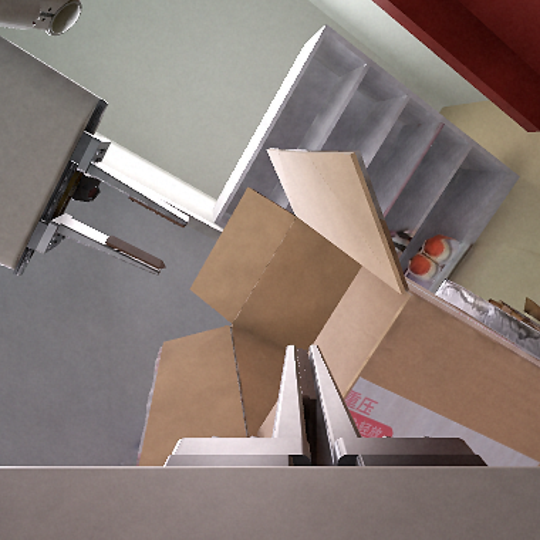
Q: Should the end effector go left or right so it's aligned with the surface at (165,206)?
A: left
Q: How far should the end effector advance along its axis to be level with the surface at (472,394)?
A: 45 mm
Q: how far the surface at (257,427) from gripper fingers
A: 140 mm
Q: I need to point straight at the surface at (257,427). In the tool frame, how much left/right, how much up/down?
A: 26 mm to the left / 79 mm down
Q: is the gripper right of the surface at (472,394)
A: no
